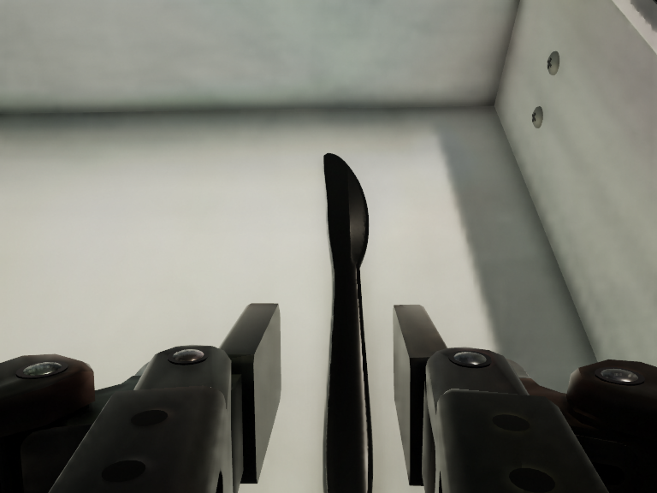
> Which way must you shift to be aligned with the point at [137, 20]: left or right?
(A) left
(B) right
A
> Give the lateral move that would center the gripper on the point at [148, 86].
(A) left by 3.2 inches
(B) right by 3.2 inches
A
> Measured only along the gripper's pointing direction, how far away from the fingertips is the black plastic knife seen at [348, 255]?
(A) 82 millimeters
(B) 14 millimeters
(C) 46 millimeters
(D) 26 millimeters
A
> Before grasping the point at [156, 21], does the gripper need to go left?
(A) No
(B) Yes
B
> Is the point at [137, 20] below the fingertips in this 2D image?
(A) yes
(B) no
B
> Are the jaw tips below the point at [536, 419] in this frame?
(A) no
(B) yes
A
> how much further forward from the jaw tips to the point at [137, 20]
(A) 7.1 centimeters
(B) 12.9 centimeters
B
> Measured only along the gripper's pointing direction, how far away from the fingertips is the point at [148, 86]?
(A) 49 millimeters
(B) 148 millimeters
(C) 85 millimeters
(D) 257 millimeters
B
